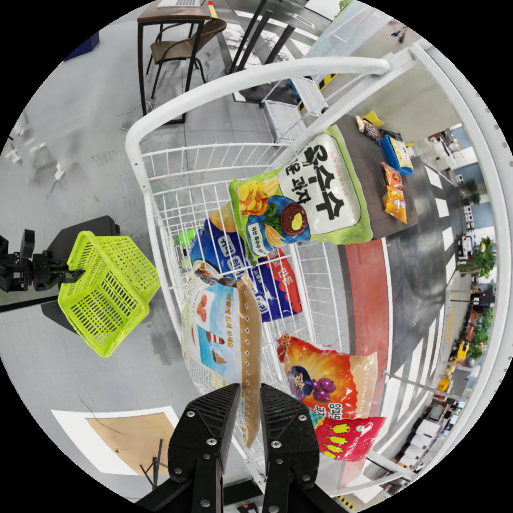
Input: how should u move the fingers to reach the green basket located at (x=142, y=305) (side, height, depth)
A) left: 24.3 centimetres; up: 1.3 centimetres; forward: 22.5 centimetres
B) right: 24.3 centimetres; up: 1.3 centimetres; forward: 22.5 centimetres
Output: A
